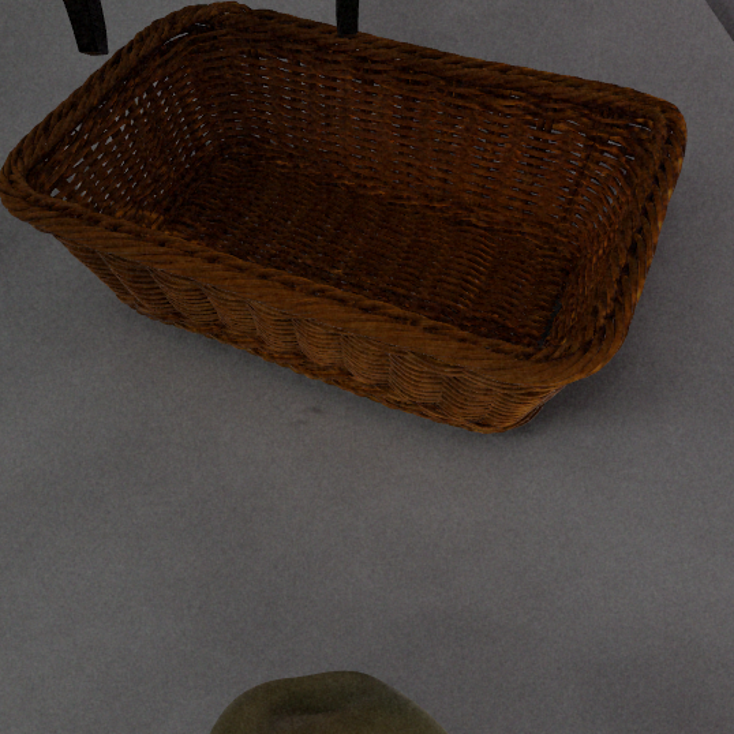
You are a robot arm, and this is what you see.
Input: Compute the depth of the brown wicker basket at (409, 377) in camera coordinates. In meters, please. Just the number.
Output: 0.352
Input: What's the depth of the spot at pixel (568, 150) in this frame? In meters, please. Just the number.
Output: 0.434
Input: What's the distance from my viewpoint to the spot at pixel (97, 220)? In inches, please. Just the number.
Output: 14.3
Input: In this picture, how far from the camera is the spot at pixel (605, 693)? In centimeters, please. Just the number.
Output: 32.3
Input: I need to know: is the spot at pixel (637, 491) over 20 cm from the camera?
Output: yep
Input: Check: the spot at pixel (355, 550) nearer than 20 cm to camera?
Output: nope
